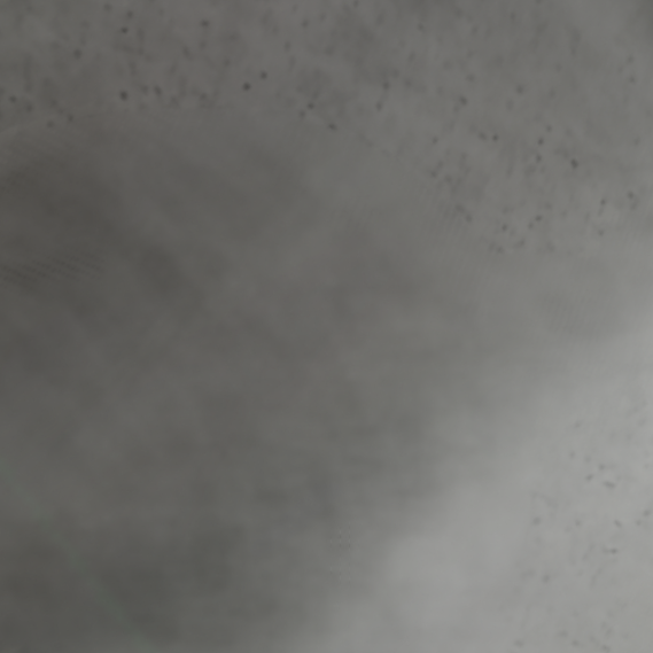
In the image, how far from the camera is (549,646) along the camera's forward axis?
21.5cm

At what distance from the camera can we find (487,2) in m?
0.205

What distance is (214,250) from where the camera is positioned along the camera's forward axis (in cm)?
21.2

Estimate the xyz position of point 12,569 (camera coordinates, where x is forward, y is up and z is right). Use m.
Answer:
(0.218, -0.069, -0.087)

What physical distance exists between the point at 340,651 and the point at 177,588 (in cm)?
5.2

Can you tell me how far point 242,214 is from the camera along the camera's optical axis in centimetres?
21.1

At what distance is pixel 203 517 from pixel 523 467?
9.6 centimetres

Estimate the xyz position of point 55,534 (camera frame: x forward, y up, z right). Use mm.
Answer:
(217, -59, -75)

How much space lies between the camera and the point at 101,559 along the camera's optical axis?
0.217m

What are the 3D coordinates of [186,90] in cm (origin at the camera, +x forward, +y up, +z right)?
(20.9, 6.9, -3.9)

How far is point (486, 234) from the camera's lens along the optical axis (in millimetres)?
209

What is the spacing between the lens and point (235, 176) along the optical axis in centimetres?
21.0

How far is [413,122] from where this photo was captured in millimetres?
208

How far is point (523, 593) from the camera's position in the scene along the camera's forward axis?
21.4 cm
